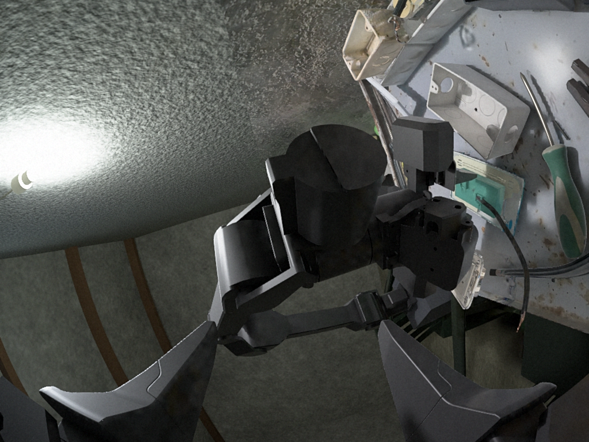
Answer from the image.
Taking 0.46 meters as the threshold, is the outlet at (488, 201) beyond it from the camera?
No
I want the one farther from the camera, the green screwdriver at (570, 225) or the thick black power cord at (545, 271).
The thick black power cord
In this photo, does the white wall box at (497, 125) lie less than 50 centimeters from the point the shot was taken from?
Yes
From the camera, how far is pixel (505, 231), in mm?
188 millimeters
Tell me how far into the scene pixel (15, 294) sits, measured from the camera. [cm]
80 centimeters
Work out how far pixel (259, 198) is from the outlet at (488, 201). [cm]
24 centimeters
